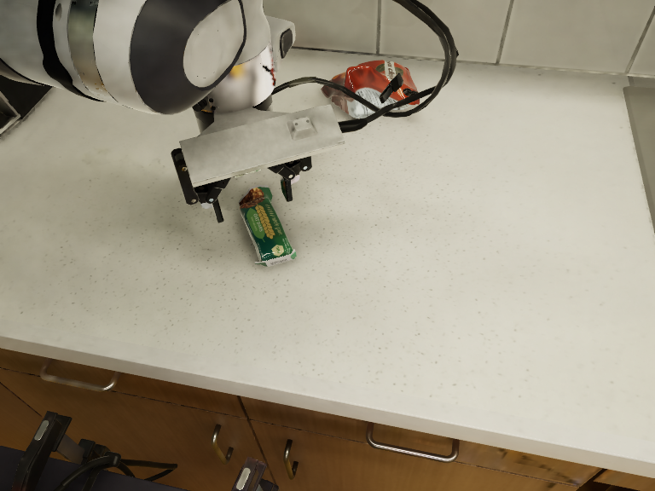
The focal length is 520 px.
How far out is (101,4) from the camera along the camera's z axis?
0.311 m

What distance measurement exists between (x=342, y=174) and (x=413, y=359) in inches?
11.48

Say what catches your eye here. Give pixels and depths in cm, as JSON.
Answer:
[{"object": "green packet", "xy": [258, 215], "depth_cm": 65.5}]

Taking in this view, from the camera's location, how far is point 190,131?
0.803 metres

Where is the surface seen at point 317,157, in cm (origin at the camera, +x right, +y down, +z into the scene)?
(-1.4, -12.7, 75.4)

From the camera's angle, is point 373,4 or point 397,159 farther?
point 373,4

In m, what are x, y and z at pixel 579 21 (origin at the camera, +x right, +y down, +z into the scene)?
(0.383, -0.341, 0.798)

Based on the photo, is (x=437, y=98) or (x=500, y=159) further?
(x=437, y=98)

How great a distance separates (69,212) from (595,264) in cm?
67.0

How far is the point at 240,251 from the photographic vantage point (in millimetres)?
650

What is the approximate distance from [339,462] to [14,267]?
0.519 metres

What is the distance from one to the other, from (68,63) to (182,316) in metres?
0.326

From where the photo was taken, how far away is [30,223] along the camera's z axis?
694 millimetres

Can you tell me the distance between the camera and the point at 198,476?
1063 millimetres

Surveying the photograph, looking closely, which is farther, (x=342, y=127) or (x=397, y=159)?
(x=397, y=159)

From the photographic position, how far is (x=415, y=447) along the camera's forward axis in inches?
26.24

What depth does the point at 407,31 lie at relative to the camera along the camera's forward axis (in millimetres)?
868

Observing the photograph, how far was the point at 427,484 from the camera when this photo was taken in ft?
2.539
